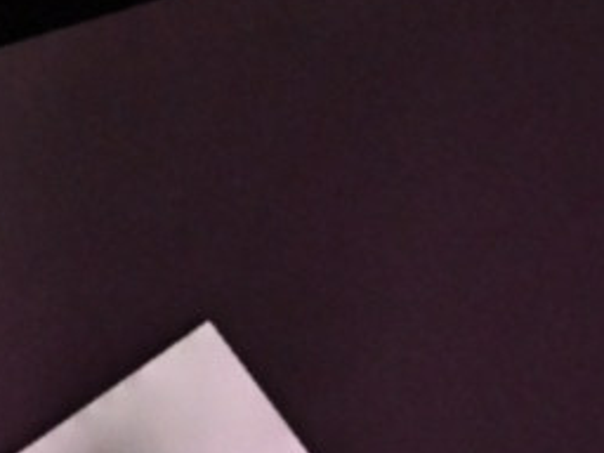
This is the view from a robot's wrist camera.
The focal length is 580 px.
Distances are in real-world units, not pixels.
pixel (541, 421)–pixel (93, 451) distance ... 15 centimetres.
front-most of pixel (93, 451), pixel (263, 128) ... Pixel (93, 451).
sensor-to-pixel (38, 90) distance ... 21 centimetres.
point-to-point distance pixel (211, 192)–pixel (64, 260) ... 6 centimetres.
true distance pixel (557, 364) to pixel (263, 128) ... 13 centimetres.
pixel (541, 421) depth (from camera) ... 24 centimetres.
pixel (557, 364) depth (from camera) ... 25 centimetres.
